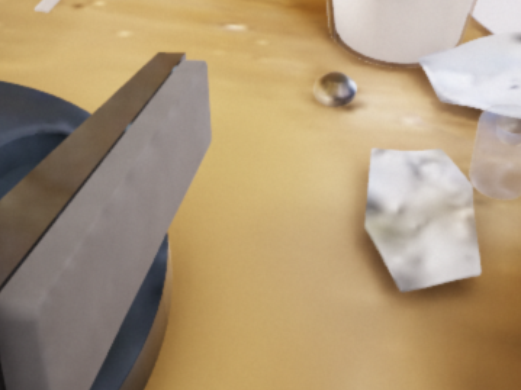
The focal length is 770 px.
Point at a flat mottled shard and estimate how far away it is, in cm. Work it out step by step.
Location: (428, 186)
Edges: (364, 222), (474, 211)
Size in pixels = sqrt((474 - 364)^2 + (222 - 211)^2) = 111 px
Actual size ≈ 3.6 cm
Depth = focal length * actual size / size in pixels = 770 * 3.6 / 111 = 25.0 cm
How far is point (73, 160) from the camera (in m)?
0.068
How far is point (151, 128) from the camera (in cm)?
7.6
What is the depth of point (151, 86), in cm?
8.7
